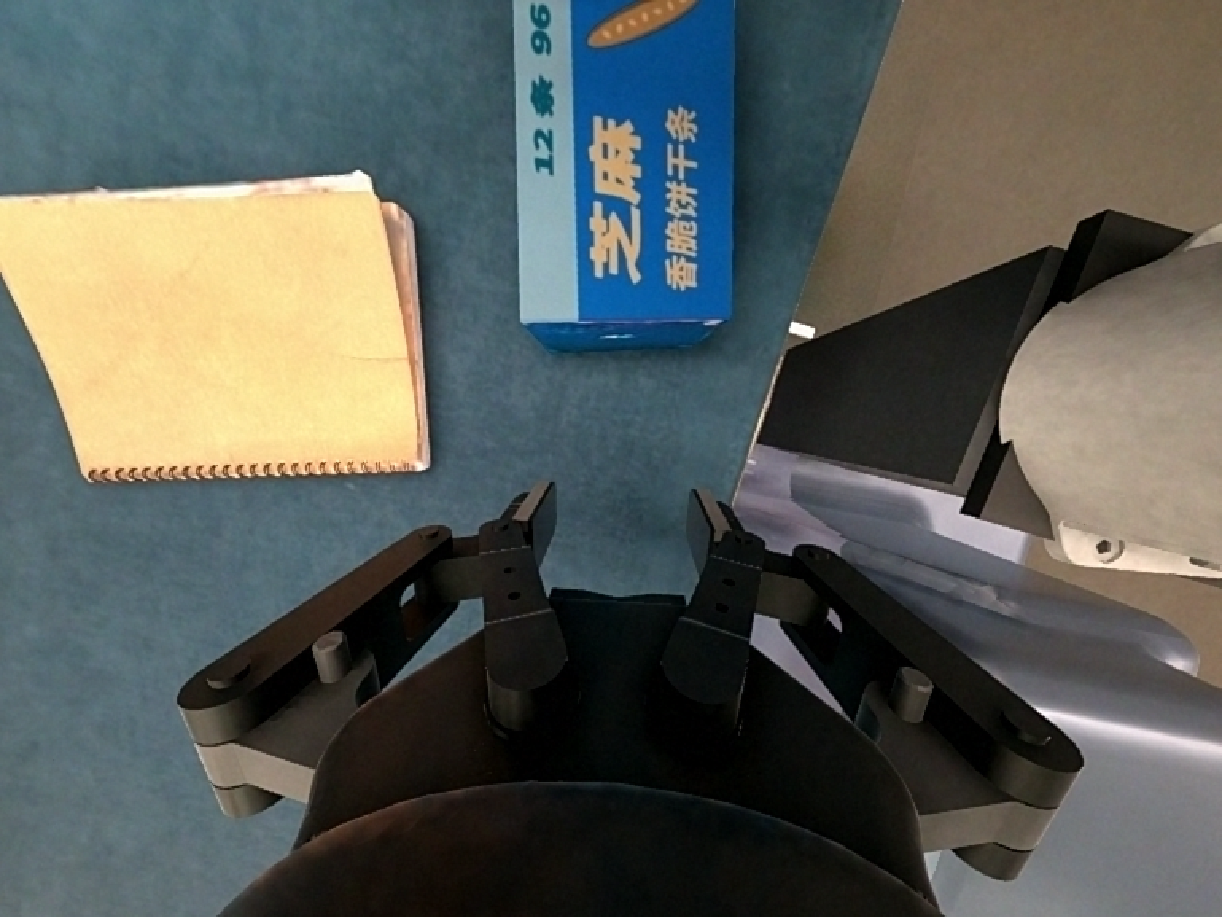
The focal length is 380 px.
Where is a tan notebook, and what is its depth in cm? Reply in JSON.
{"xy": [112, 306], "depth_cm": 20.1}
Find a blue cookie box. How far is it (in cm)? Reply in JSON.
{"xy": [659, 225], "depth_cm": 16.5}
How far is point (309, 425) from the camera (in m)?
0.216
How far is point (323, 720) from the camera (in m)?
0.062
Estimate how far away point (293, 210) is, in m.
0.187
